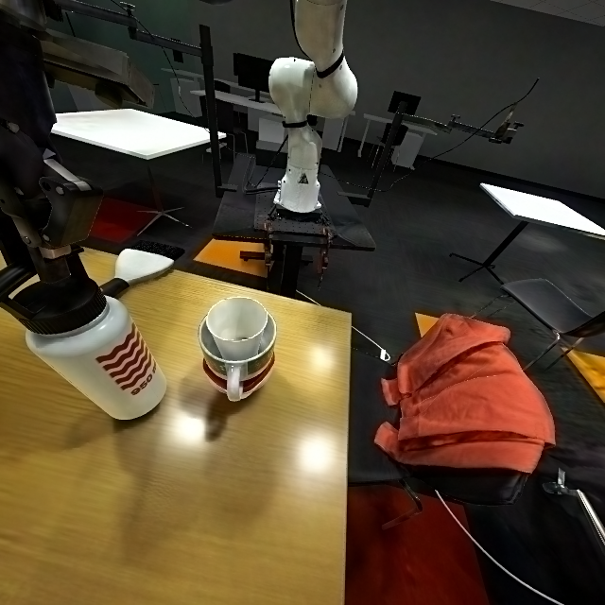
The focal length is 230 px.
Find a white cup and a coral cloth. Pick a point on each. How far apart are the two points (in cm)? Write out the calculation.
White cup: at (240, 335), depth ≈ 42.3 cm
Coral cloth: at (482, 383), depth ≈ 51.3 cm
Difference across the image ≈ 54.0 cm
Depth difference = 51.3 - 42.3 = 9.0 cm
Total distance = √(difference across the image² + depth difference²) = √(54.0² + 9.0²) = 54.7 cm
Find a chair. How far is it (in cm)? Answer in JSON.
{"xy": [555, 323], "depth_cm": 126.8}
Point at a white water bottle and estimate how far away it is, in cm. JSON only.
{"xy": [133, 386], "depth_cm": 32.2}
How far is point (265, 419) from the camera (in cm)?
42.5
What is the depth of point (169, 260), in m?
0.658
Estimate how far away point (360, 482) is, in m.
0.590
